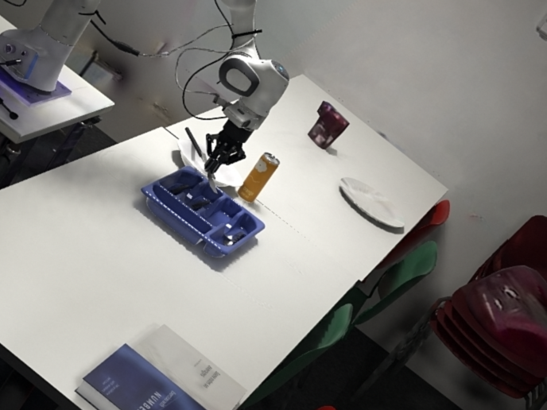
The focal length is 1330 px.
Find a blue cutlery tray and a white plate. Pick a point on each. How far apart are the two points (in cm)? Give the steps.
Blue cutlery tray: at (226, 223), depth ≈ 362.4 cm
White plate: at (391, 217), depth ≈ 449.1 cm
Gap in the image plane ≈ 54.6 cm
Depth gap = 449.1 - 362.4 = 86.7 cm
Straight-line distance = sqrt(gap in the image plane^2 + depth gap^2) = sqrt(54.6^2 + 86.7^2) = 102.5 cm
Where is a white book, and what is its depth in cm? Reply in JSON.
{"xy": [154, 350], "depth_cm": 279.9}
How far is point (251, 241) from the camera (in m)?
3.663
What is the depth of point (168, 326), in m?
2.917
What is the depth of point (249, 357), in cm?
309.6
